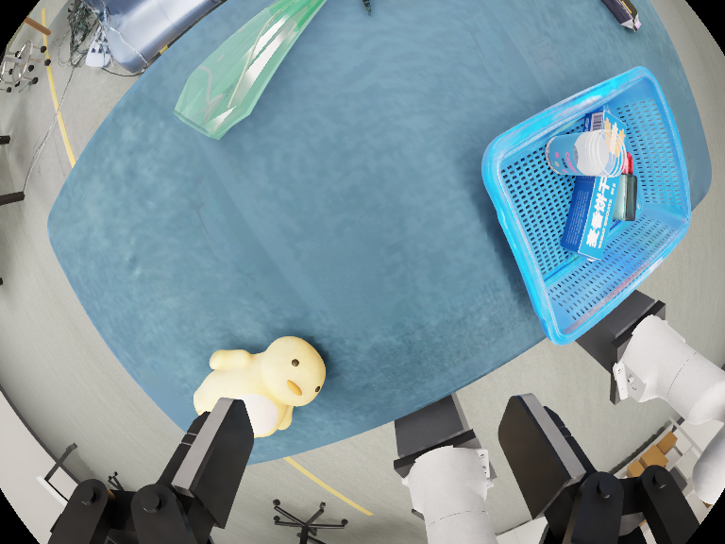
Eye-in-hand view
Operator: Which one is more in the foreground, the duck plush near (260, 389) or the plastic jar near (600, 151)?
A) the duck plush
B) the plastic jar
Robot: B)
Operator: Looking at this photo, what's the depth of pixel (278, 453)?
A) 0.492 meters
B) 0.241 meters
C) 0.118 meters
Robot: A)
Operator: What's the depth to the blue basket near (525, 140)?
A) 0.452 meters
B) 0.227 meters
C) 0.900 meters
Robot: B)
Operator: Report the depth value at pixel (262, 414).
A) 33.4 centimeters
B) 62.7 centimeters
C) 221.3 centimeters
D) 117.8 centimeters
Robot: A)
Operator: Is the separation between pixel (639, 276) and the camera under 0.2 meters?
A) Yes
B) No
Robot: B)
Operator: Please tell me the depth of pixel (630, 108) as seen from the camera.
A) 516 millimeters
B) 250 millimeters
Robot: B)
